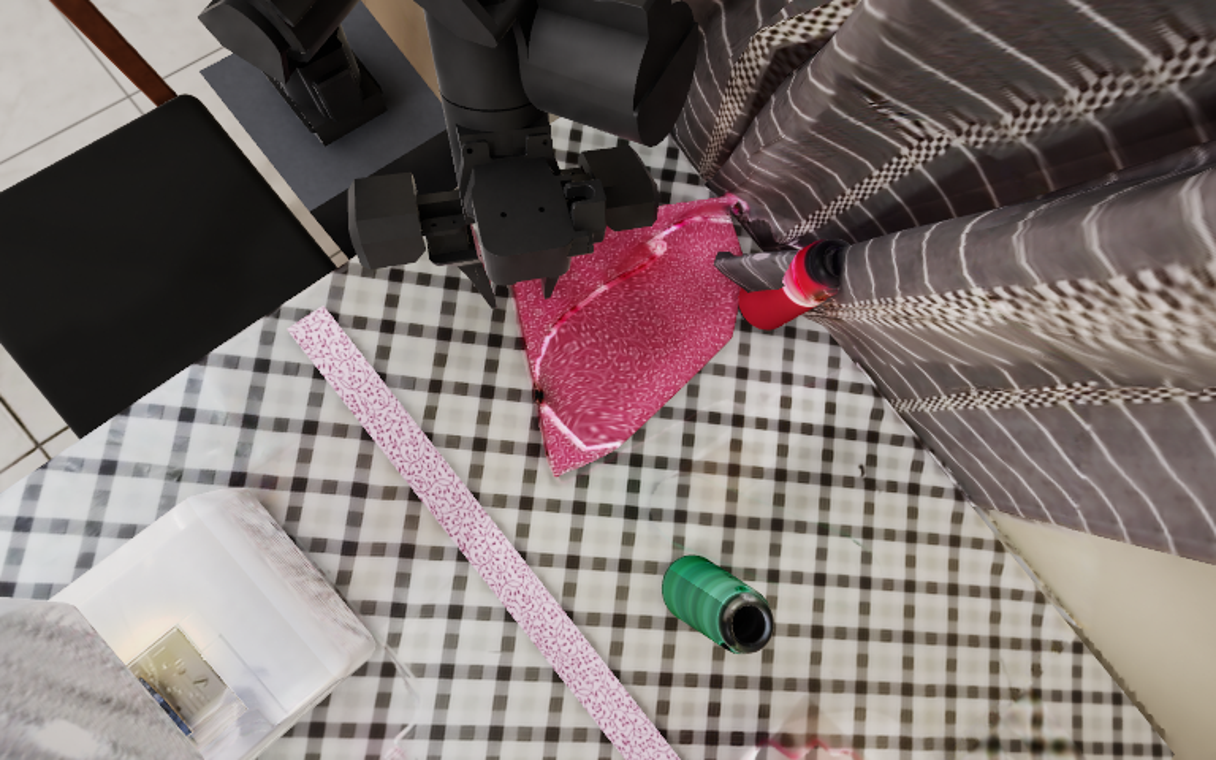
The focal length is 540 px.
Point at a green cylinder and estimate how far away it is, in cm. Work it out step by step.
Position in the image: (725, 618)
Edges: (700, 633), (736, 577)
Size in pixels = sqrt((736 - 700)^2 + (633 - 577)^2) = 67 px
True size: about 4.3 cm
Distance from the camera = focal length * true size / size in pixels = 540 * 4.3 / 67 = 34.7 cm
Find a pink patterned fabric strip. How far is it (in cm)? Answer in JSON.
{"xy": [567, 651], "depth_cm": 41.0}
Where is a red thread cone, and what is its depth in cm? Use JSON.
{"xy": [760, 312], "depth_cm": 44.4}
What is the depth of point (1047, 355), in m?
0.313
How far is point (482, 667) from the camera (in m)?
0.402
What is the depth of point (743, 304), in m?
0.461
